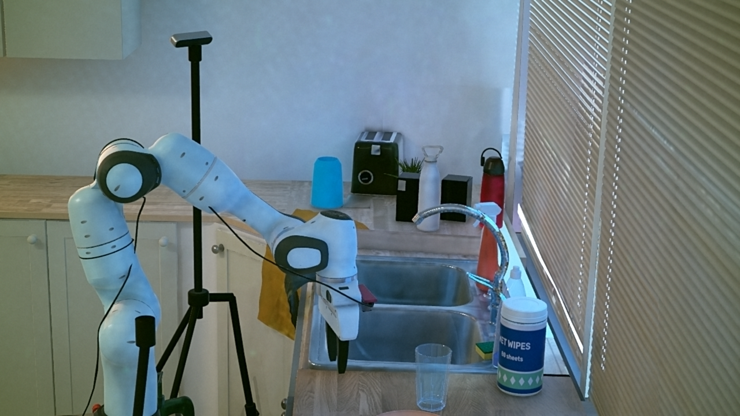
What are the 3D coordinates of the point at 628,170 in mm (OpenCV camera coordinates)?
(530, -77, 2452)

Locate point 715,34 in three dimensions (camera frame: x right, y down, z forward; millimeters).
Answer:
(535, -269, 1850)

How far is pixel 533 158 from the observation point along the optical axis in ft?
12.794

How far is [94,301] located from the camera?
4.154 meters

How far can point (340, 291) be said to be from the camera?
8.173ft

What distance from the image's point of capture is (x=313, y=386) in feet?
8.944

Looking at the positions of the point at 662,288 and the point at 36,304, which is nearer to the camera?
the point at 662,288

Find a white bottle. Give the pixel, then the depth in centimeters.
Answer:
(428, 181), 388.8 centimeters

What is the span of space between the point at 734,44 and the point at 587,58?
4.073 ft

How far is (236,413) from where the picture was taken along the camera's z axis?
4.140 m

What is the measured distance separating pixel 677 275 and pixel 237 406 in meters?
2.368

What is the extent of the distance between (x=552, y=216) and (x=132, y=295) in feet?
4.748

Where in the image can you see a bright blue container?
(325, 174)

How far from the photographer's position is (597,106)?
112.21 inches

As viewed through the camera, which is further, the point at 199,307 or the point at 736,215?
the point at 199,307

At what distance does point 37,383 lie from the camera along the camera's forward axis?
422.8 centimetres

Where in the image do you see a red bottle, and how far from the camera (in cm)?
(491, 178), 392.2 cm

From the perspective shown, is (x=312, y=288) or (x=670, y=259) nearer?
(x=670, y=259)

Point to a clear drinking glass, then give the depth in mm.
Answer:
(430, 363), 2574 mm

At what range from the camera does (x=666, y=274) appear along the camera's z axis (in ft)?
6.993

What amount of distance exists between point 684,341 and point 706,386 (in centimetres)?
13.9
